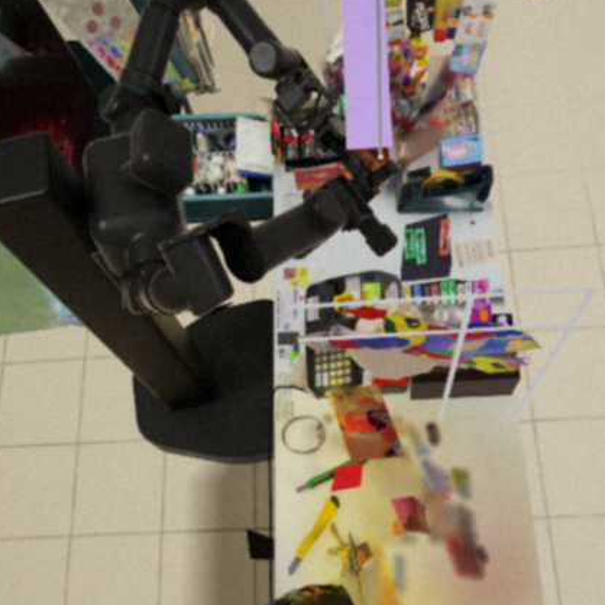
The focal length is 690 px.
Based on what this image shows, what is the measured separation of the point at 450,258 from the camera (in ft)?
5.167

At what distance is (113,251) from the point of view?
1.383 meters

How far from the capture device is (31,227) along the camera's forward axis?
4.453 feet

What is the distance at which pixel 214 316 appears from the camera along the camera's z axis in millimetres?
2579

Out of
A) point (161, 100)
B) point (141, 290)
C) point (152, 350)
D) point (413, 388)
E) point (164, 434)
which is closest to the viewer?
point (141, 290)

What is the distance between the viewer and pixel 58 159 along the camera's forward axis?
1.361 metres

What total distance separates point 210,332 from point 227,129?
873 millimetres

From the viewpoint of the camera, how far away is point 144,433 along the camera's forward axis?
2419mm

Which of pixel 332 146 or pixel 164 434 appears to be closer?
pixel 332 146

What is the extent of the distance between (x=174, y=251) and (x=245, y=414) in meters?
1.441

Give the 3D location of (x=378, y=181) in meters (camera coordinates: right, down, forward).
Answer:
(0.150, -0.238, 1.376)

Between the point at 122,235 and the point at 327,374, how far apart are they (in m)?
0.506

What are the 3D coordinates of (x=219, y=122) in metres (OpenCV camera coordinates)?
(-0.226, -0.489, 1.916)

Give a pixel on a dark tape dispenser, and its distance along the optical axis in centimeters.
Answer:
(430, 190), 162.7 centimeters

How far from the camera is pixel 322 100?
182.5 cm

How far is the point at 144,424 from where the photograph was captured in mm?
2429

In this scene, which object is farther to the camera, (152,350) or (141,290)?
(152,350)

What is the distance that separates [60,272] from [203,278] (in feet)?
1.985
